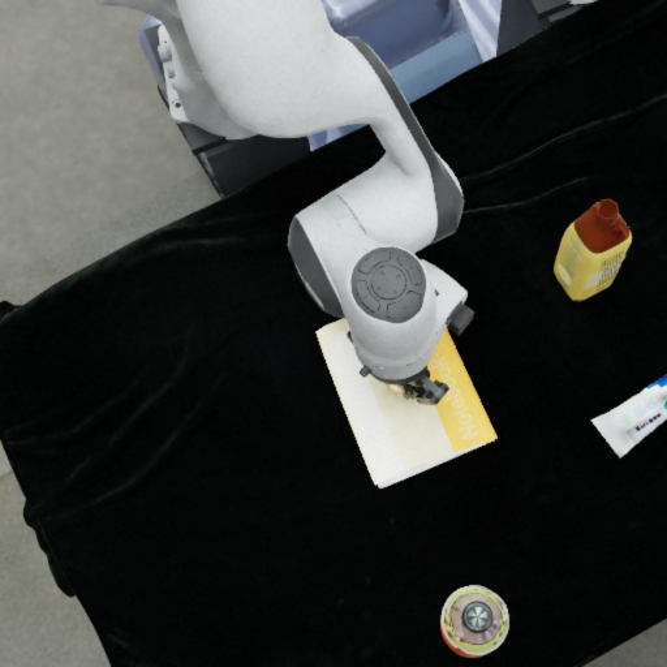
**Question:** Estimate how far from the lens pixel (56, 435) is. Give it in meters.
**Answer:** 1.34 m

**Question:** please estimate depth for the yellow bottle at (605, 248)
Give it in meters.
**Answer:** 1.19 m

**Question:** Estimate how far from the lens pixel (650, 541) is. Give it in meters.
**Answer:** 1.24 m

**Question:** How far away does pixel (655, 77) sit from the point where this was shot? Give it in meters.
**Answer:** 1.42 m

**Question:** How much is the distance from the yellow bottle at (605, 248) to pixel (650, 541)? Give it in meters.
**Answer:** 0.34 m

